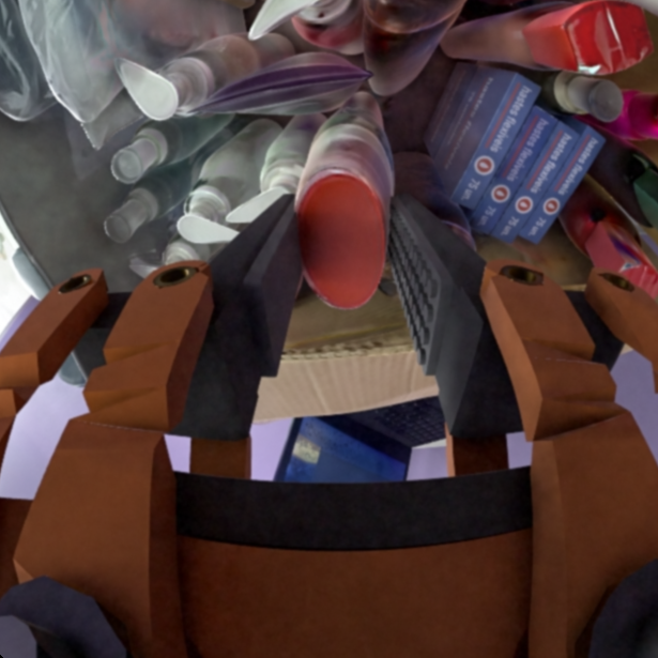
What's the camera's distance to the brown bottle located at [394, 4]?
About 2.9 inches

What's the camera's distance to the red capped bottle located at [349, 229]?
About 3.4 inches

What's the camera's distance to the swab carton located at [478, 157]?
About 5.7 inches

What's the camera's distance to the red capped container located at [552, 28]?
About 2.2 inches

